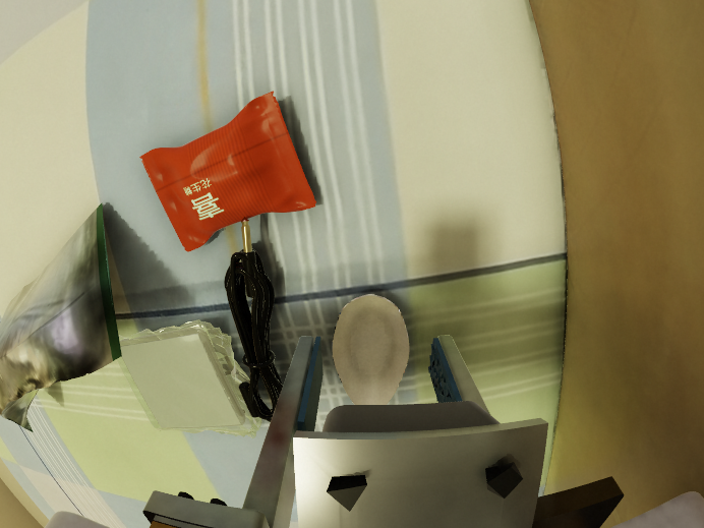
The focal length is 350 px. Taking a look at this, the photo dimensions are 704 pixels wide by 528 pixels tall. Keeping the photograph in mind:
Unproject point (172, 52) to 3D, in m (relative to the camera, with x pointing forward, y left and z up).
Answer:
(0.123, 0.081, 0.093)

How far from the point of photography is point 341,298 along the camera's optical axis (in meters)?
0.158

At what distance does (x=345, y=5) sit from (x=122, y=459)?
32.1cm

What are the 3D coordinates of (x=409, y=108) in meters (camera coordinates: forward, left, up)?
(0.130, -0.023, 0.062)

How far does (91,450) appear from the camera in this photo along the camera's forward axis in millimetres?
204

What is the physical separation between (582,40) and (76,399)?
34.6 cm

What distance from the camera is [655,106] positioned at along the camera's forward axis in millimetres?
64

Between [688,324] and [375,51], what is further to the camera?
[375,51]

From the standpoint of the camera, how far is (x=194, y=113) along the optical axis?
133 mm

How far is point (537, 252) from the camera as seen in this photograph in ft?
0.484

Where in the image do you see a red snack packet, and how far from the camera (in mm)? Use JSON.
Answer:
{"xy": [217, 167], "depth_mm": 121}

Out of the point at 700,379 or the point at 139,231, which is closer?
the point at 700,379

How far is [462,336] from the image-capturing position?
16.2cm

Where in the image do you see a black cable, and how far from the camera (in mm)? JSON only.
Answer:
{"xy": [259, 315], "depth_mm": 143}

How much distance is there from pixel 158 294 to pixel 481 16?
199mm

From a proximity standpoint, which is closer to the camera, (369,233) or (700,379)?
(700,379)

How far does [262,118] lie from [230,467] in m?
0.206

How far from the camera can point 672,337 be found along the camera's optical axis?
0.073 meters

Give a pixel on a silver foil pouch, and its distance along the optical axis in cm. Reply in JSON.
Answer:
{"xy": [45, 351], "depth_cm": 10.6}

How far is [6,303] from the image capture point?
0.550 ft

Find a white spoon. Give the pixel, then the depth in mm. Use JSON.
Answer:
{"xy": [355, 355], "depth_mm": 162}
